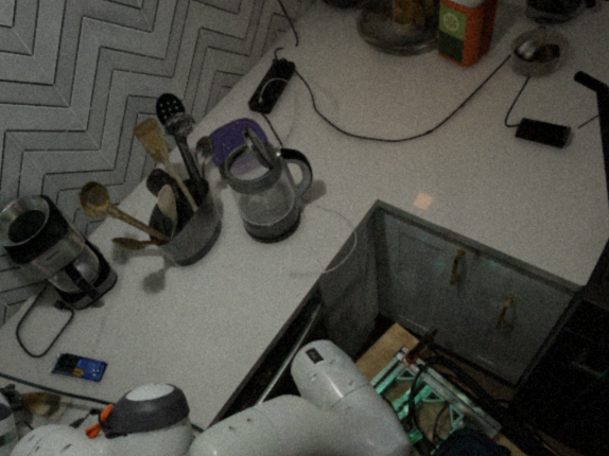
the orange canister seen at [475, 22] range from camera = 1.43 meters
camera range to the point at [149, 356] = 1.19 meters
the point at [3, 260] z distance from camera = 1.22 meters
distance from the orange canister seen at [475, 22] to the glass electric kettle seen at [261, 203] = 0.78 meters
